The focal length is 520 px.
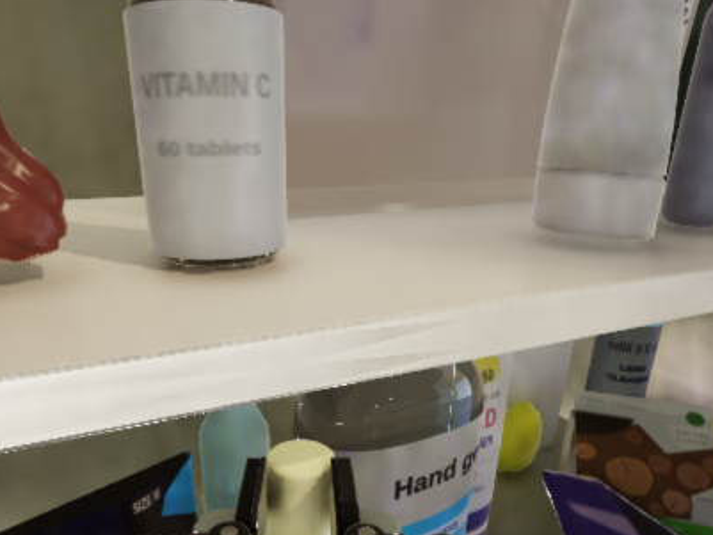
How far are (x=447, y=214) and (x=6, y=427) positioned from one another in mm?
231

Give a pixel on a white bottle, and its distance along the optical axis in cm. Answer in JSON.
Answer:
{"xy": [635, 38], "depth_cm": 18.3}

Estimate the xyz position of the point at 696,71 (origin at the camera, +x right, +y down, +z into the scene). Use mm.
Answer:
(136, -77, 238)

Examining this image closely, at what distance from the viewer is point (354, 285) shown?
5.76 inches

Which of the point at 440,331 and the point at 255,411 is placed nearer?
the point at 440,331

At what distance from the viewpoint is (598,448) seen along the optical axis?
1.341 ft

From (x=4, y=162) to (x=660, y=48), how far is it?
198mm

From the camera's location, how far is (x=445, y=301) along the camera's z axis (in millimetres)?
134

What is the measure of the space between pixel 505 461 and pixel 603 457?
83 millimetres

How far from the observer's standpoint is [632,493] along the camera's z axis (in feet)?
1.257

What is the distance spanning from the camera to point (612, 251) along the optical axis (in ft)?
0.649

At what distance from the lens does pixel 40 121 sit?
310mm

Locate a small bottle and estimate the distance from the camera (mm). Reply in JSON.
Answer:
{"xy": [208, 79], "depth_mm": 140}

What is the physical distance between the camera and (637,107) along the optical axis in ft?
0.618

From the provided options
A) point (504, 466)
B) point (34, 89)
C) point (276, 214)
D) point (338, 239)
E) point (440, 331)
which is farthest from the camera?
point (504, 466)

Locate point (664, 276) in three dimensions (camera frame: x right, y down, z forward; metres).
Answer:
(0.090, 0.004, 0.166)

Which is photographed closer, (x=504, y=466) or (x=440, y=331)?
(x=440, y=331)

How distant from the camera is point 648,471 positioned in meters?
0.394

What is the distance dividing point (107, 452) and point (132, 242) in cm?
25.2
